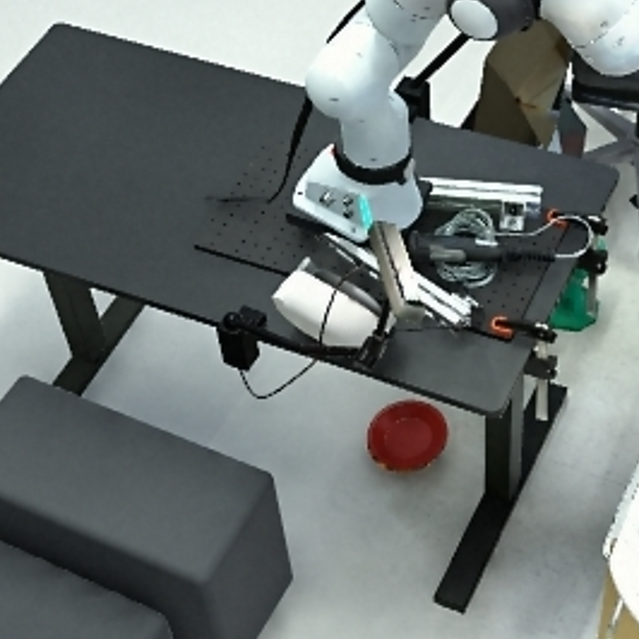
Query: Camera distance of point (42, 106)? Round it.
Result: 2.8 m
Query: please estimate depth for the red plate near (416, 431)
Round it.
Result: 3.1 m
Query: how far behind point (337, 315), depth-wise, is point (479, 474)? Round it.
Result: 0.8 m
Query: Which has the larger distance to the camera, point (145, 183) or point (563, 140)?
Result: point (563, 140)
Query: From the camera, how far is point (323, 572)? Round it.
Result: 2.9 m
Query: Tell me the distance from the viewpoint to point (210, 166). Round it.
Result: 2.7 m
